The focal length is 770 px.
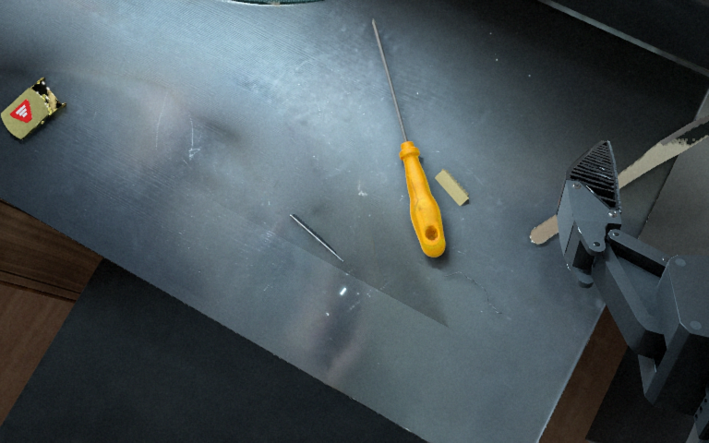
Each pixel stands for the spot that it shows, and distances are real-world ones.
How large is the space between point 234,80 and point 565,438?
3.057 ft

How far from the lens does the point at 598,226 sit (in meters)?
0.370

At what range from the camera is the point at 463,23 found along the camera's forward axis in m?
0.705

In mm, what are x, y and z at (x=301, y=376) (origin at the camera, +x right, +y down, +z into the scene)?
(-77, 223, 1108)

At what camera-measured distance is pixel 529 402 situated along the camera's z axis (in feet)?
2.063

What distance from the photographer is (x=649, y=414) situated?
104.1 cm

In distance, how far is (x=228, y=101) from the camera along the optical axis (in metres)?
0.707

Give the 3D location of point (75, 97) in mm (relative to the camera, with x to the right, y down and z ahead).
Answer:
(-262, -117, 721)

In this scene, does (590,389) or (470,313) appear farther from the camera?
(590,389)

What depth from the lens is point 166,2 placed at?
73.5cm

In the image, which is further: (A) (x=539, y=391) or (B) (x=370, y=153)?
(B) (x=370, y=153)

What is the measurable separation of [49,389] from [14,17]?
0.603m

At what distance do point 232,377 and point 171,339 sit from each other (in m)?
0.109

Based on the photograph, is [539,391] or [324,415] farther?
[324,415]

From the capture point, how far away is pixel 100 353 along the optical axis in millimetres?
1138

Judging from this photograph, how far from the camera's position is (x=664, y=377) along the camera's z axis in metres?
0.331

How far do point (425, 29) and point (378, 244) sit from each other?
20.5cm
